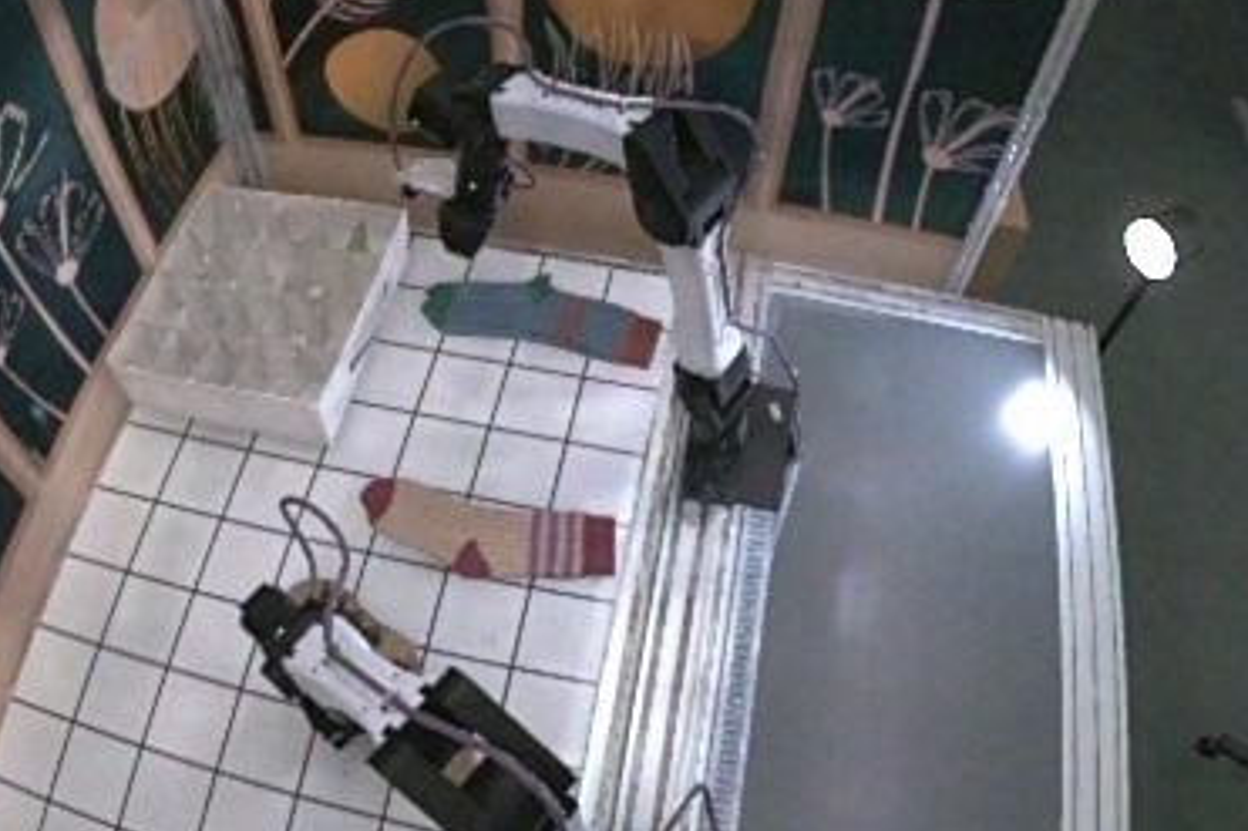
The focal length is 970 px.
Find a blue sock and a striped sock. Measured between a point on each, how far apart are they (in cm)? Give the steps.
Blue sock: pixel (563, 314), depth ≈ 129.1 cm
Striped sock: pixel (516, 543), depth ≈ 110.4 cm
Offset across the image ≈ 28.5 cm
Depth offset = 129.1 − 110.4 = 18.7 cm
Straight-line distance = √(offset across the image² + depth offset²) = √(28.5² + 18.7²) = 34.1 cm
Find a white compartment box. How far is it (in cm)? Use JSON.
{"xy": [253, 274], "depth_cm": 122.4}
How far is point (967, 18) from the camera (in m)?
1.03
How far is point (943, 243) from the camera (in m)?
1.34
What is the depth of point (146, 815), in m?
0.87
